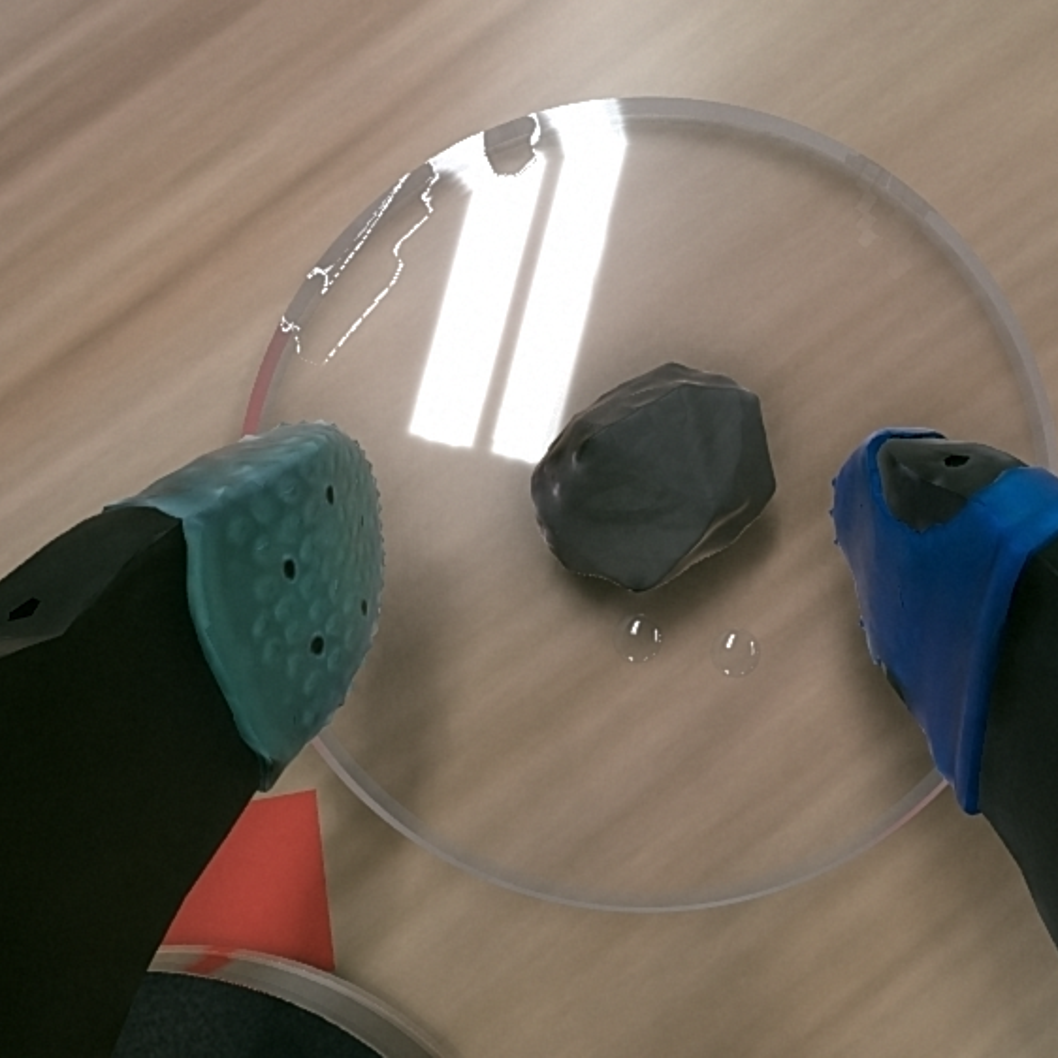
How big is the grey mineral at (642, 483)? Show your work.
Physical span: about 2.7 cm
Endpoints: (544, 542), (762, 412)
Span in pixels = sqrt((762 - 544)^2 + (542 - 412)^2) = 254 px
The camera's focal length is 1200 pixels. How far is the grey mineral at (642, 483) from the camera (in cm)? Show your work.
Depth = focal length * physical span / span in pixels = 1200 * 2.7 / 254 = 12.8 cm
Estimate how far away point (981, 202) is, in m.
0.144
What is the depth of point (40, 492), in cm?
14.1
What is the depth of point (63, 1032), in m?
0.084
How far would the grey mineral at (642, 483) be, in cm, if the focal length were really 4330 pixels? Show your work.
Depth = focal length * physical span / span in pixels = 4330 * 2.7 / 254 = 46.0 cm
